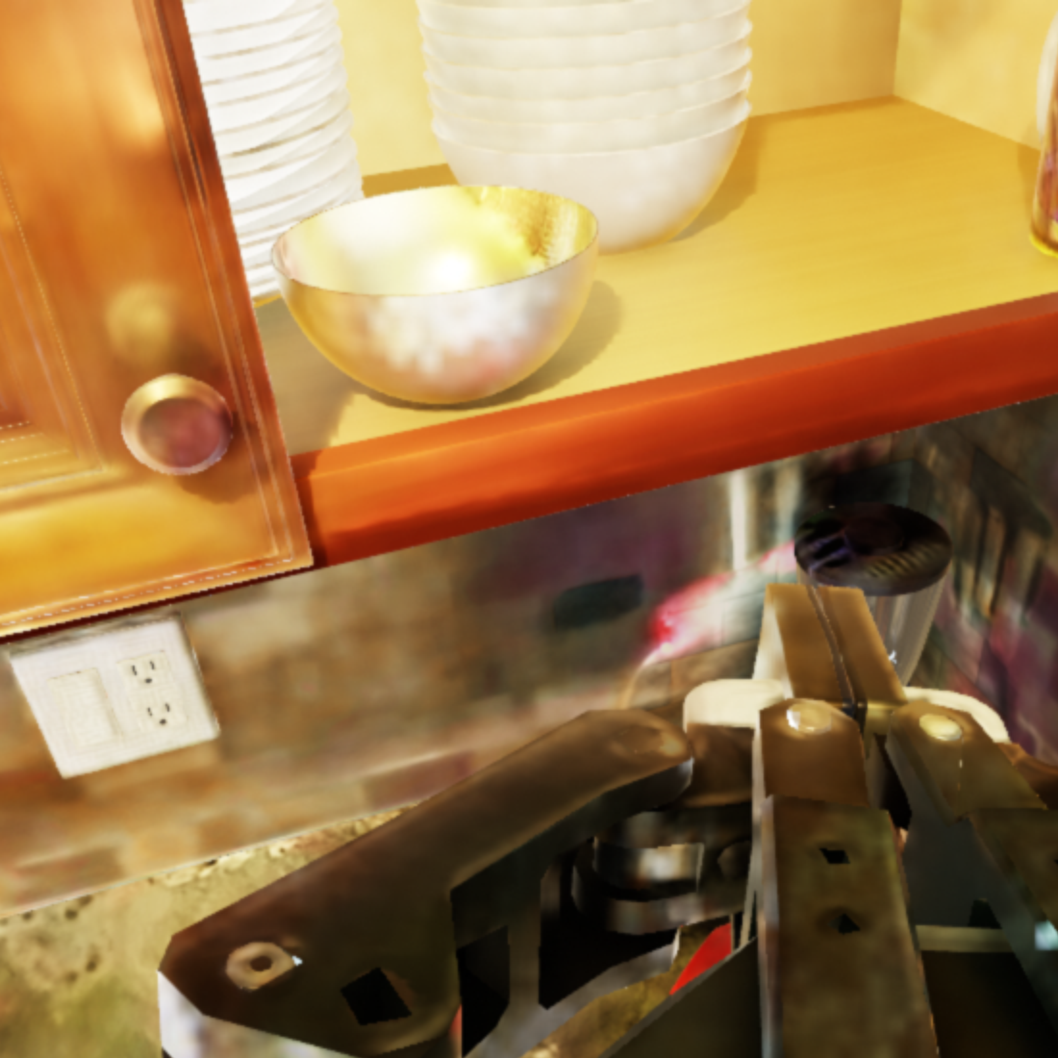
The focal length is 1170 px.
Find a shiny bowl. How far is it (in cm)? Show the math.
Location: (372, 308)
Endpoints: (281, 294), (588, 294)
Apparent span = 588 - 281 = 307 px
Actual span ≈ 10.8 cm
Distance = focal length × actual span / apparent span = 1170 × 10.8 / 307 = 41.2 cm
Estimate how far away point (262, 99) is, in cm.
46.0
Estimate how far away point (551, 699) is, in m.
1.009
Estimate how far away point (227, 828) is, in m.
0.971
